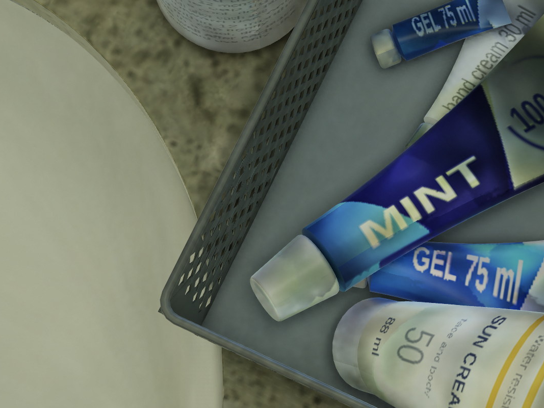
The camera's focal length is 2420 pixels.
The scene depth at the point at <447, 106> is 866 millimeters.
Of the toothpaste tube near <422, 188> and the point at <114, 227>, the camera is closer to the toothpaste tube near <422, 188>.
Measured point to point, the point at <277, 401> and the point at <83, 251> are 178 millimeters apart.
